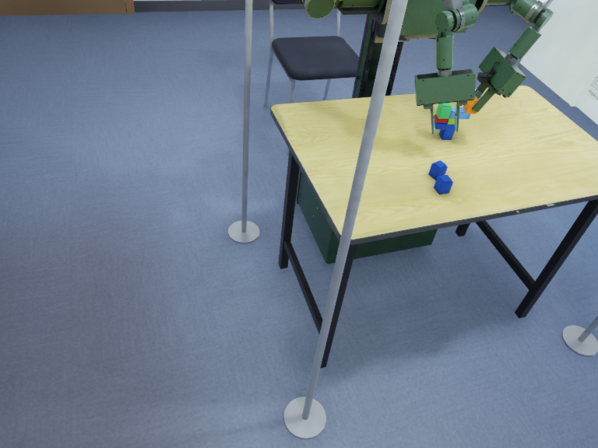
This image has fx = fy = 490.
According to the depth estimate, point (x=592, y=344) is 1.93 m from the camera.
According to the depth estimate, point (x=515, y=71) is 1.34 m from the camera.
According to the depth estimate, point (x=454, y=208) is 1.31 m from the camera.
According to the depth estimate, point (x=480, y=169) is 1.45 m from the camera.
